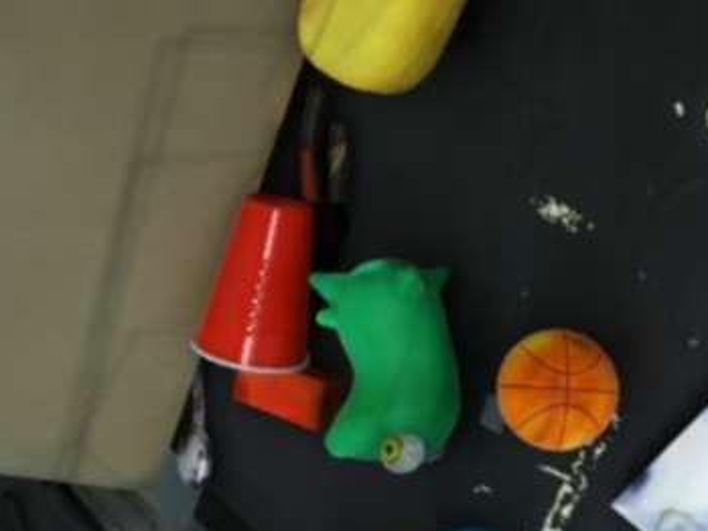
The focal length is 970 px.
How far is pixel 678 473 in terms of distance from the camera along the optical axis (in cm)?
46.7

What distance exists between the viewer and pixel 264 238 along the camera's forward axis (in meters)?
0.592

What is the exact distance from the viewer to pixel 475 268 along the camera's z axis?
22.42 inches

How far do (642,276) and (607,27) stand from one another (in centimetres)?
13.6

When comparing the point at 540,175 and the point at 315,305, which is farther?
the point at 315,305

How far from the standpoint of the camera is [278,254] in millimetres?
593

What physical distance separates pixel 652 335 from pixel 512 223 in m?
0.104

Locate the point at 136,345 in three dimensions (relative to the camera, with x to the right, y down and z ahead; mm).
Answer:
(-140, 52, 647)

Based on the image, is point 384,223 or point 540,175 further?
point 384,223

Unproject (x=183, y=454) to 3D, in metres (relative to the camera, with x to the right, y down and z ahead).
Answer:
(-0.121, 0.136, 0.712)

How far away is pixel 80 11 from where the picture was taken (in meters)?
0.556

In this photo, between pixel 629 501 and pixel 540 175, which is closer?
pixel 629 501

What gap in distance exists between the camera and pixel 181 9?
56.8 centimetres

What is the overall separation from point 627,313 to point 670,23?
153 millimetres

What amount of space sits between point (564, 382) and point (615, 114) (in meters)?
0.149

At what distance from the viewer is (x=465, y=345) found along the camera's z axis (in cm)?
57.6

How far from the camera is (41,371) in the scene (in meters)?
0.639
